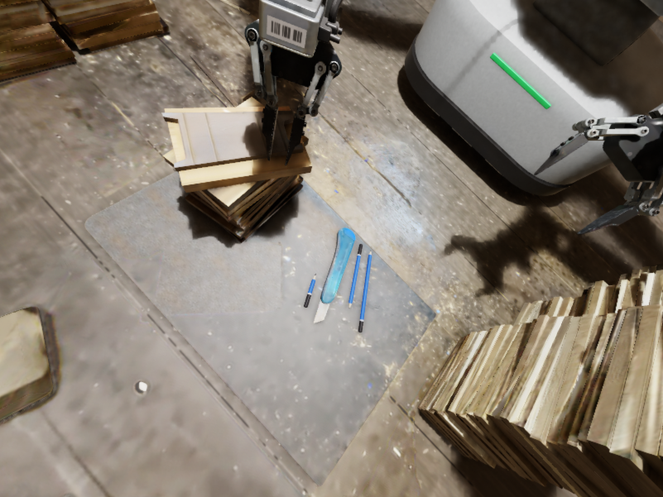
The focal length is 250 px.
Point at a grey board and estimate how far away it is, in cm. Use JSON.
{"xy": [166, 255], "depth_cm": 41.3}
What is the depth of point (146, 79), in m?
0.53
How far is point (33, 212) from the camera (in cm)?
40.3
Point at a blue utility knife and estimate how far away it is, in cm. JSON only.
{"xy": [329, 294], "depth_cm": 44.6}
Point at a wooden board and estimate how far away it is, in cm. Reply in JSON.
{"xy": [197, 175], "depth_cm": 31.3}
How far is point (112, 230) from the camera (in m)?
0.40
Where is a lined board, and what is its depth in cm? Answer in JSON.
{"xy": [247, 138], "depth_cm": 33.9}
